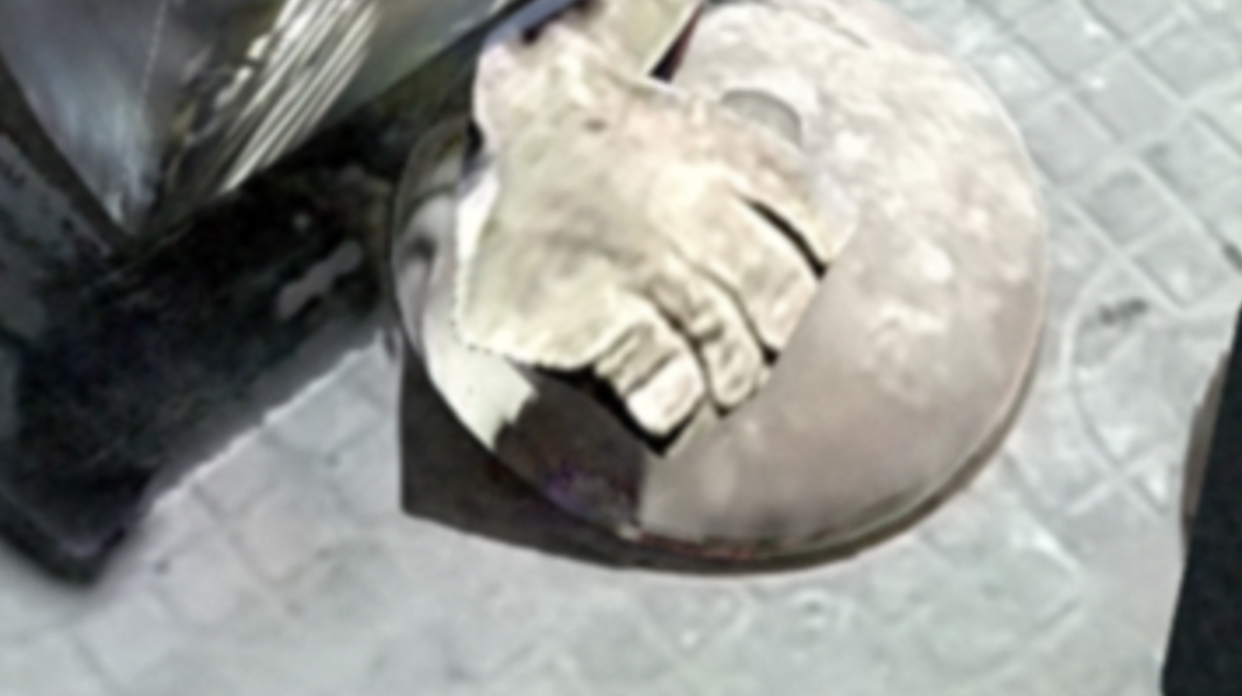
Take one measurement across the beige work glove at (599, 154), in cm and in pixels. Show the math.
True size ≈ 16.4 cm
Endpoints: (476, 85), (821, 280)
Size in pixels = sqrt((821 - 476)^2 + (280 - 85)^2) = 396 px
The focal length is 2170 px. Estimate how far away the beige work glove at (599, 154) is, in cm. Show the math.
Distance = focal length * true size / size in pixels = 2170 * 16.4 / 396 = 89.9 cm
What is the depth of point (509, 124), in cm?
89.4
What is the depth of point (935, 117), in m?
0.966
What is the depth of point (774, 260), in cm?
89.1
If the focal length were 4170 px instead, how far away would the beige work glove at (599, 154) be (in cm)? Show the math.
Distance = focal length * true size / size in pixels = 4170 * 16.4 / 396 = 172.7 cm
